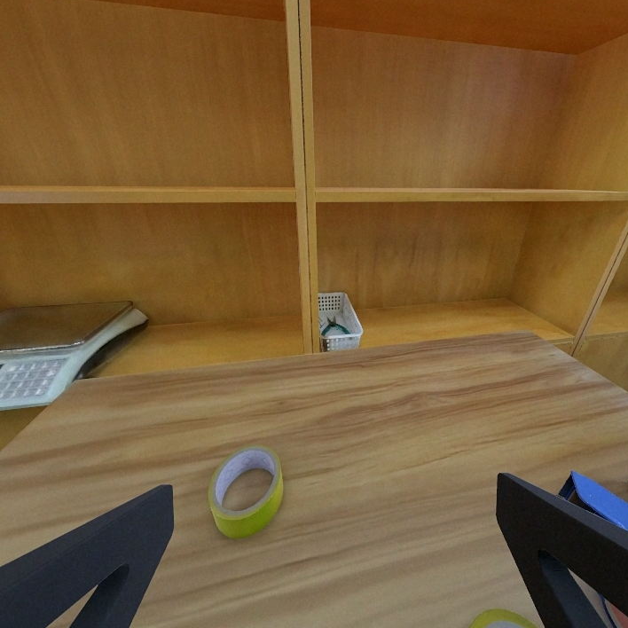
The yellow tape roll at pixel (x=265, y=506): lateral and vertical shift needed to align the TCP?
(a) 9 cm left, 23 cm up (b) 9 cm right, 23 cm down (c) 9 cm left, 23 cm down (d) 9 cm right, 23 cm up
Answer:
(c)
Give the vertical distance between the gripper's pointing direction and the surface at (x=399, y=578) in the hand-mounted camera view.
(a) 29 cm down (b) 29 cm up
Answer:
(a)
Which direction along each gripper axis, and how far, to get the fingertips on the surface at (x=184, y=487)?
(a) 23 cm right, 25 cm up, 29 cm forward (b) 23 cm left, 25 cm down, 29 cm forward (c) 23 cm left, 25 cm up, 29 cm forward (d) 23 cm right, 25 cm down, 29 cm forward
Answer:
(b)
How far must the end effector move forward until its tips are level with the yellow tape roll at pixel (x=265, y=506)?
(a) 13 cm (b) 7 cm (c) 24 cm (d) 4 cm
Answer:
(c)
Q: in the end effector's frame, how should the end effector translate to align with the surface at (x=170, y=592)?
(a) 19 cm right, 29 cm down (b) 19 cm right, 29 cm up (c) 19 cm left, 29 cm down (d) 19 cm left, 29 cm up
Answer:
(c)
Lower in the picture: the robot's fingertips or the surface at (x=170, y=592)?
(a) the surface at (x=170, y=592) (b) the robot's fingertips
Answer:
(a)
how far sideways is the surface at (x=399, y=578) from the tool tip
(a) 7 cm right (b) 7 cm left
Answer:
(a)
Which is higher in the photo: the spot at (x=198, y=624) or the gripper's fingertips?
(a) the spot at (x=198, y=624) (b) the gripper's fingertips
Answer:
(b)
